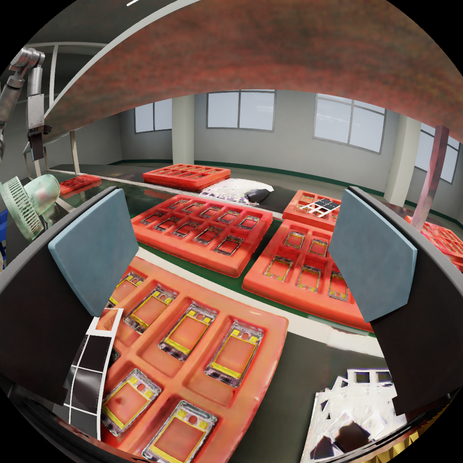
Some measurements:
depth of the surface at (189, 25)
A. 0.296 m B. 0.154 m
B
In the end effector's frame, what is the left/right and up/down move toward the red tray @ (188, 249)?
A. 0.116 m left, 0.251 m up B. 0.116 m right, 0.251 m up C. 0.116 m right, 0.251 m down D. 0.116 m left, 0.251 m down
D
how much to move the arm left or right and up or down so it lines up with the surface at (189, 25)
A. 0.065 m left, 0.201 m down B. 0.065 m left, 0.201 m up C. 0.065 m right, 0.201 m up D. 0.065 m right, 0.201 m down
B
